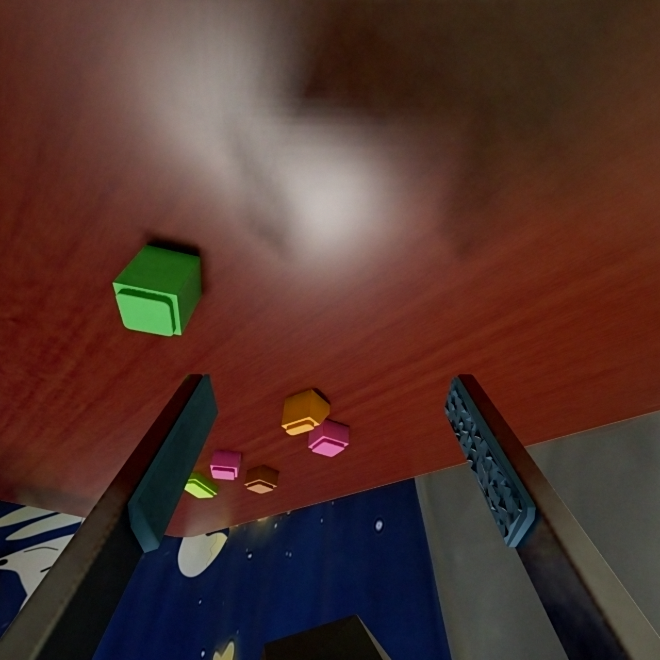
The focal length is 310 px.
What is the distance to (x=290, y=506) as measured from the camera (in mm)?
541

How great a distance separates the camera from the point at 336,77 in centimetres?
12.8

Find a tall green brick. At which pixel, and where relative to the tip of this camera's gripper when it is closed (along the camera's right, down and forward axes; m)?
[158,276], offset (-0.095, -0.055, 0.044)

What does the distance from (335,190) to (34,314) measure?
239 mm

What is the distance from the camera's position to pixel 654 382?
0.271 metres

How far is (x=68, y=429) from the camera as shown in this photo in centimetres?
35.4

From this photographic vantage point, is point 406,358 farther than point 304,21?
Yes

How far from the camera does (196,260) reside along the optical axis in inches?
7.36

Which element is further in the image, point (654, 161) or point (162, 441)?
point (654, 161)

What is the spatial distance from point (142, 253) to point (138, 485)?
144 mm

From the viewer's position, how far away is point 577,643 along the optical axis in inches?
2.45

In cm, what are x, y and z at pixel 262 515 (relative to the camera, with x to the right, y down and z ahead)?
(-12.9, 35.3, 58.4)

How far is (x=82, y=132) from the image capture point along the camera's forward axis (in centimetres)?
14.4

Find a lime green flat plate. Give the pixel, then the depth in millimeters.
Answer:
(202, 488), 447 millimeters

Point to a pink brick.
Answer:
[331,445]

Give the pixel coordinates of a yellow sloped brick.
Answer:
(306, 407)

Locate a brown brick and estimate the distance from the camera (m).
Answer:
(263,476), 0.407 m

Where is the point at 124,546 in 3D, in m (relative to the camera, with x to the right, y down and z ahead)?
(-0.050, 0.053, 0.075)

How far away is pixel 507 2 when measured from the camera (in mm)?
112

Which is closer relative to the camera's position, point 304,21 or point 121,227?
point 304,21

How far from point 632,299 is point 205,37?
0.283 m

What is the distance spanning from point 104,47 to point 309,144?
8.7 centimetres
